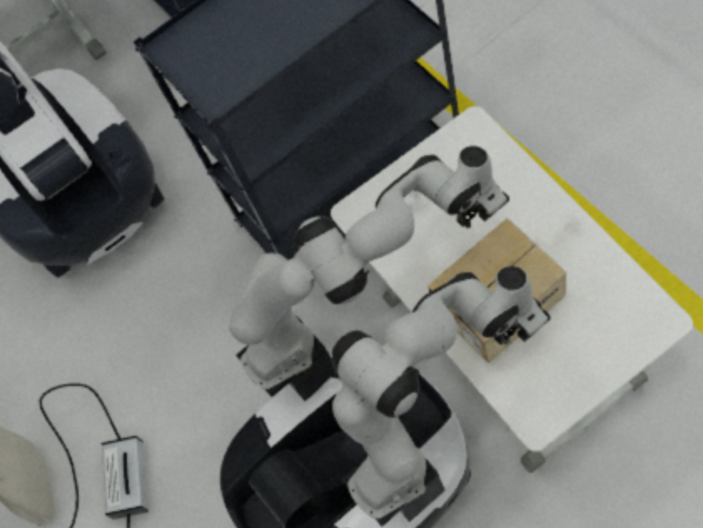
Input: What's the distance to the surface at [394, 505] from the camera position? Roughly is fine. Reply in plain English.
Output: Estimated at 9 feet.
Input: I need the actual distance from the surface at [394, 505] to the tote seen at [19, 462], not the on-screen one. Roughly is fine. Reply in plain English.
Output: They're about 4 feet apart.
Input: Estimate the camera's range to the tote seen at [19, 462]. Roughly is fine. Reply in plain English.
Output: 11 feet, roughly.
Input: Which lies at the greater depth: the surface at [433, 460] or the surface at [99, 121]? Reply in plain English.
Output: My answer is the surface at [99, 121].
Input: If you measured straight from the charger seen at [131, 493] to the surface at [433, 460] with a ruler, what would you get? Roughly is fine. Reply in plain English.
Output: About 4 feet.
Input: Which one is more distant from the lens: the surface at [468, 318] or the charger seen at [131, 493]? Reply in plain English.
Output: The charger seen at [131, 493], I'd say.
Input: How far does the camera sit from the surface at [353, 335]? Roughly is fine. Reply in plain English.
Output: It's about 7 feet away.
